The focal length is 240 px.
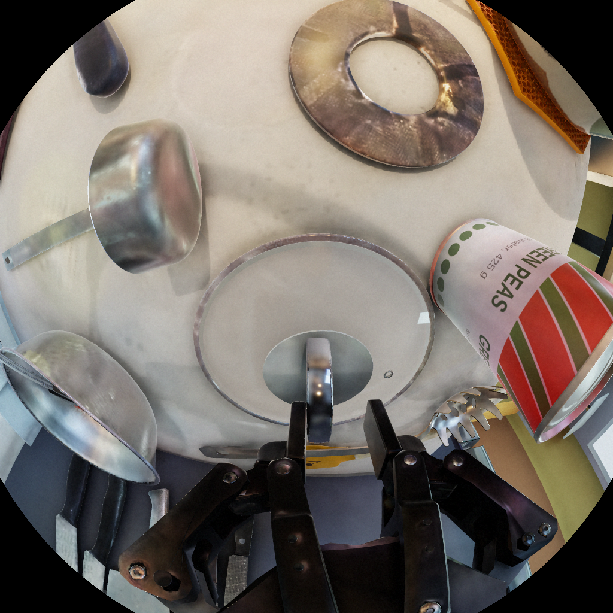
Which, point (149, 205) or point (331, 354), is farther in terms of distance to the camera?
point (331, 354)

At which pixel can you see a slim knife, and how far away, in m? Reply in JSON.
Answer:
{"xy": [82, 463], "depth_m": 0.175}

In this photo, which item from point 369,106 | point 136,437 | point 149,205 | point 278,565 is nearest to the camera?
point 278,565

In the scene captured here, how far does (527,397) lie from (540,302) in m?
0.04

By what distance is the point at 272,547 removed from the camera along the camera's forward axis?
189mm

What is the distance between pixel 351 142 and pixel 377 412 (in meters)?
0.13

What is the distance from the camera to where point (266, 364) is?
0.14 metres

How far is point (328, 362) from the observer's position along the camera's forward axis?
11.8 centimetres

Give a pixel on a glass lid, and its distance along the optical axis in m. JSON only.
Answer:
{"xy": [248, 324], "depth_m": 0.136}

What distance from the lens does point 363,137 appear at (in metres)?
0.10

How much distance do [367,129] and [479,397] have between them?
0.27 meters

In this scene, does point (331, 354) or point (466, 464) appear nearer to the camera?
point (466, 464)

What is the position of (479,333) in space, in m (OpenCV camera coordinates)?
(0.082, 0.013, 0.095)

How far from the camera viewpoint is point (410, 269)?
0.427 ft

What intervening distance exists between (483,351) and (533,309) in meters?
0.04

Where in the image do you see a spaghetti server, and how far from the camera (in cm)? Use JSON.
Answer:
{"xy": [485, 392], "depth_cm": 20.0}

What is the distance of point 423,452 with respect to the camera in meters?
0.08

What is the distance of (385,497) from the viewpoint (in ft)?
0.24

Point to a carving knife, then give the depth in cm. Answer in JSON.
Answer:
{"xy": [112, 494], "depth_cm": 16.4}

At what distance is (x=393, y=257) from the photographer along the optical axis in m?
0.13

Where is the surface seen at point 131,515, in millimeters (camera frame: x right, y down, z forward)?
(-221, 265, 164)
